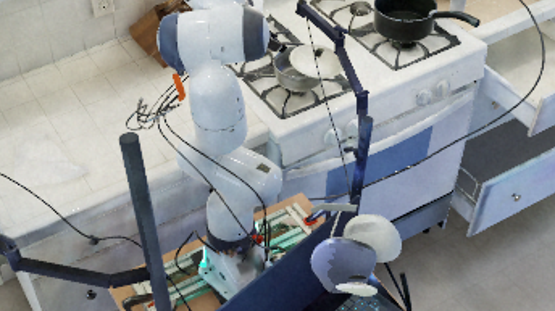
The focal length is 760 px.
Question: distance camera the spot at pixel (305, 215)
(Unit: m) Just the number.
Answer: 2.05

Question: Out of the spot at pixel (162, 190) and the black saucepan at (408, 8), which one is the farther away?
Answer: black saucepan at (408, 8)

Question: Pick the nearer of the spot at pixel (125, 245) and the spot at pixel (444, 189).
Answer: spot at pixel (125, 245)

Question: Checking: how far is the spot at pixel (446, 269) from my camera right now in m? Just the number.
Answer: 2.96

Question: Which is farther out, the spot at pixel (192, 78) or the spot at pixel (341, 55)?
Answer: spot at pixel (341, 55)

